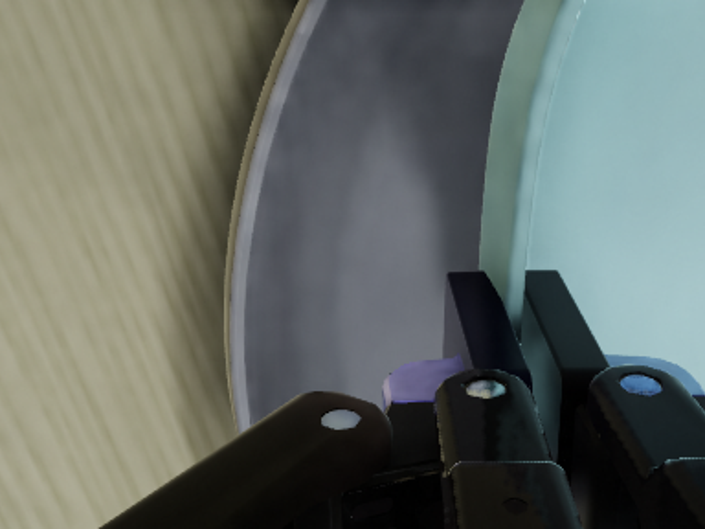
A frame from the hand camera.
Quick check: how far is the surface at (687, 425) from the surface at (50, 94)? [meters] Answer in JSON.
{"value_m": 0.123}
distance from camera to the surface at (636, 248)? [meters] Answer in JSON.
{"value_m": 0.196}
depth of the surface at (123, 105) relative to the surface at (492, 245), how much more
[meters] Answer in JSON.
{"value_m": 0.030}
